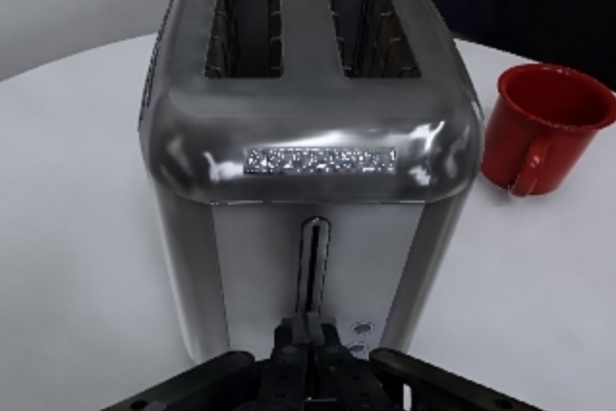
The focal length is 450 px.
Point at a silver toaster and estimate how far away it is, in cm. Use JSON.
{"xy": [336, 134], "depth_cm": 16.4}
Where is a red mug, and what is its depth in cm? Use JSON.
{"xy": [535, 141], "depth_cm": 35.2}
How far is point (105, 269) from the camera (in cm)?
35.1
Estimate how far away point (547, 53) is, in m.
0.831
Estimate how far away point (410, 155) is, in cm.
16.4
